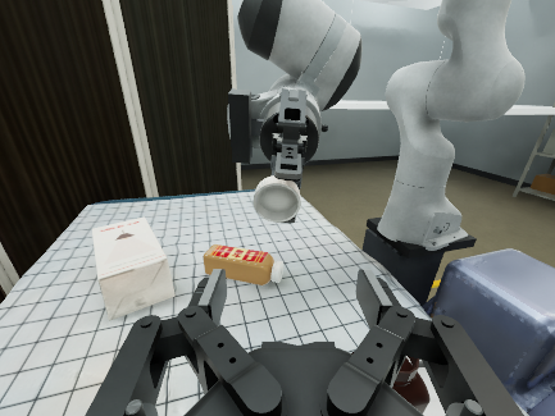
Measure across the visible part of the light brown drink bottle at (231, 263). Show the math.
Actual size ≈ 14.0 cm
Edge pixels: (202, 259), (271, 269)
Apparent size = √((271 − 202)² + (269 − 259)²) = 70 px
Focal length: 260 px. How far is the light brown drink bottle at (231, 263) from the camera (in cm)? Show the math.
Depth = focal length × actual size ÷ apparent size = 260 × 14.0 ÷ 70 = 52.0 cm
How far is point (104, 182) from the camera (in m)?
0.96
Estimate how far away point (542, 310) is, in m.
0.42
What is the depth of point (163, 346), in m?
0.12
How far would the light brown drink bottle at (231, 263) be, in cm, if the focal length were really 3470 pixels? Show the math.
Depth = focal length × actual size ÷ apparent size = 3470 × 14.0 ÷ 70 = 694.0 cm
